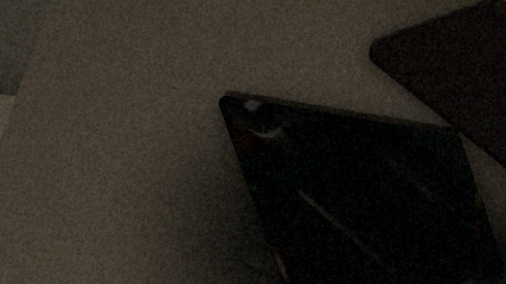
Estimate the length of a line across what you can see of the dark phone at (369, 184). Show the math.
Physical span ≈ 13.1 cm
Edges: (260, 223), (465, 151)
Span in the image = √((465 − 260)² + (223 − 151)²) = 217 px
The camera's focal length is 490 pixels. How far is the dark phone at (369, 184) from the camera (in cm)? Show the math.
Depth = focal length × physical span / span in the image = 490 × 13.1 / 217 = 29.6 cm
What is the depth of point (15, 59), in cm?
107.2
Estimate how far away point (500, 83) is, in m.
0.307
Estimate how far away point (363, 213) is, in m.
0.293
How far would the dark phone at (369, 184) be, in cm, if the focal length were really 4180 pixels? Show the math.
Depth = focal length × physical span / span in the image = 4180 × 13.1 / 217 = 252.3 cm
